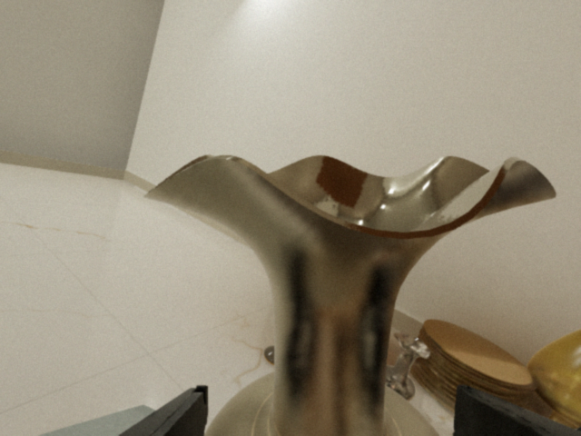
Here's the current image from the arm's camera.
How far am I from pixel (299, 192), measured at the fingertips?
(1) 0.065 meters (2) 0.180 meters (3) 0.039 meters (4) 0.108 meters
(1)
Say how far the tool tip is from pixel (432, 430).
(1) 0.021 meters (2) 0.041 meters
(2)
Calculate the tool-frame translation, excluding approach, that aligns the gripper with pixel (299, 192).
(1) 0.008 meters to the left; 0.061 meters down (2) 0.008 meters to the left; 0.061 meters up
(2)
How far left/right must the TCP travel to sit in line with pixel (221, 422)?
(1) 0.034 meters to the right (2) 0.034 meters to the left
(2)
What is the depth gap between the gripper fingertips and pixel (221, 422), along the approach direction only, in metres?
0.011 meters
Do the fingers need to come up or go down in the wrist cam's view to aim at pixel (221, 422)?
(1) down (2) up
(1)
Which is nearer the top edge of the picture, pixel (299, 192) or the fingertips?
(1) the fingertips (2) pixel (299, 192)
(2)
